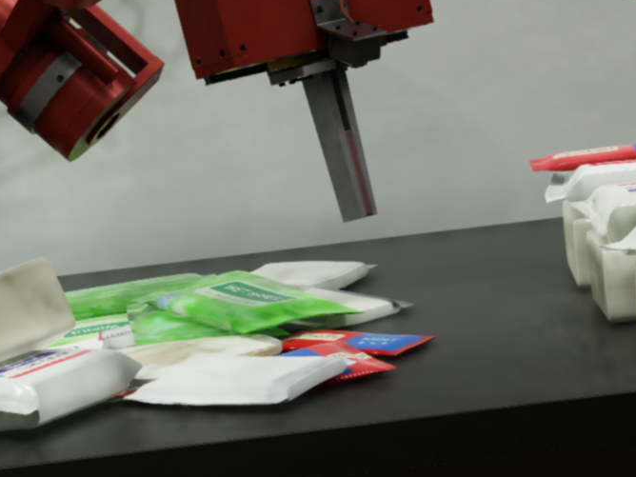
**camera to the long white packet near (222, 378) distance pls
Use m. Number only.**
2.32

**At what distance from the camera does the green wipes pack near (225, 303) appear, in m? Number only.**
2.49

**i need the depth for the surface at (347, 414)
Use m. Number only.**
2.25

